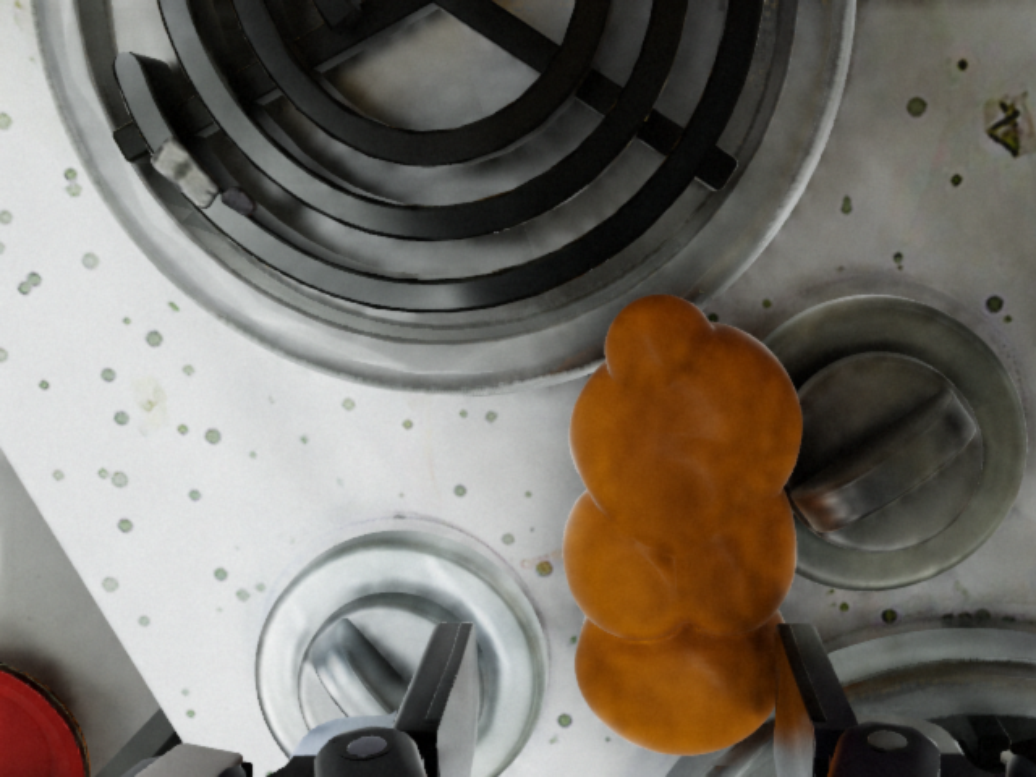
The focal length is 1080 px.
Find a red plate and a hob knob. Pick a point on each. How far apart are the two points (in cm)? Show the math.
Red plate: pixel (34, 685), depth: about 77.4 cm
Hob knob: pixel (884, 426), depth: about 18.2 cm
Gap across the image: about 50.9 cm
Depth gap = 77.4 - 18.2 = 59.2 cm
Total distance = sqrt(gap across the image^2 + depth gap^2) = sqrt(50.9^2 + 59.2^2) = 78.1 cm
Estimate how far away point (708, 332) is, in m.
0.167
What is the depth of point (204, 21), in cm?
16.9
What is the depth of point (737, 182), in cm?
17.5
